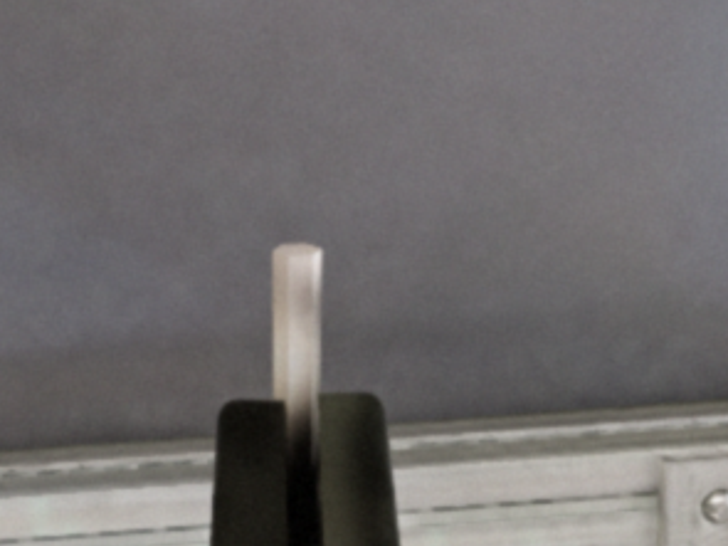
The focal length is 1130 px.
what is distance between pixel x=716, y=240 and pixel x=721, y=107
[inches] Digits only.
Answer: 2.0
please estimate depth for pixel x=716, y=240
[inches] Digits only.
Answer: 17.1
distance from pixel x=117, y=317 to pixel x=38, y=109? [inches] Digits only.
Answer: 3.3
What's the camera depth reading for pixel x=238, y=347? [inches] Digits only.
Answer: 17.0
